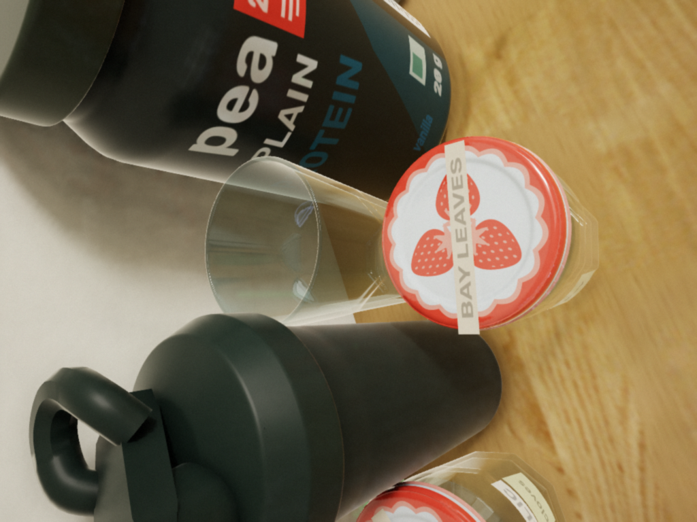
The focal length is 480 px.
Which is at less depth: pixel x=221, y=87 or pixel x=478, y=336? Answer: Pixel x=221, y=87.
Need depth of pixel x=338, y=323 from the camera. Round it. Answer: 34cm.
is pixel x=56, y=51 closer than 8cm to the camera Answer: No.
Pixel x=122, y=92 is it farther from camera than pixel x=412, y=156? Answer: No.
Estimate the distance from the camera to pixel x=183, y=181. Round it. Answer: 29cm.
how far apart pixel x=56, y=51 and pixel x=338, y=323
Round it. Answer: 23cm.
